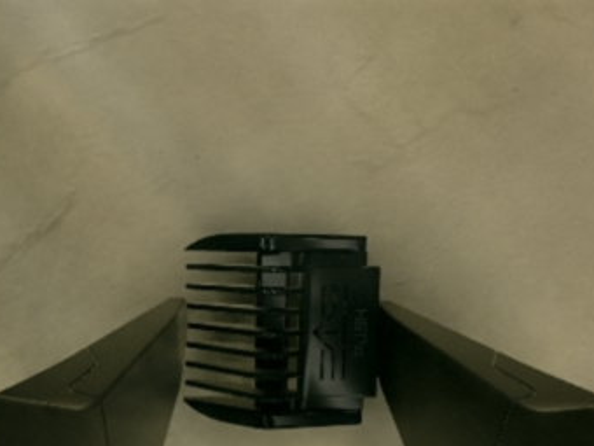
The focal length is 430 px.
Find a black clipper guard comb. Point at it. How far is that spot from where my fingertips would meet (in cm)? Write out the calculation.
Where the fingertips would meet: pixel (272, 318), depth: about 11.1 cm
Black clipper guard comb: pixel (336, 368), depth: about 10.5 cm
Forward = object depth - fingertip depth = 10.5 - 11.1 = -0.6 cm
Right of the fingertips: about 1.5 cm
Down from the fingertips: about 1.1 cm
Total distance = sqrt(forward^2 + right^2 + down^2) = sqrt((-0.6)^2 + 1.5^2 + 1.1^2) = 2.0 cm
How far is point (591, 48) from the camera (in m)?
0.133
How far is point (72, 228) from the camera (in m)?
0.132
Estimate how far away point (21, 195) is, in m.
0.131
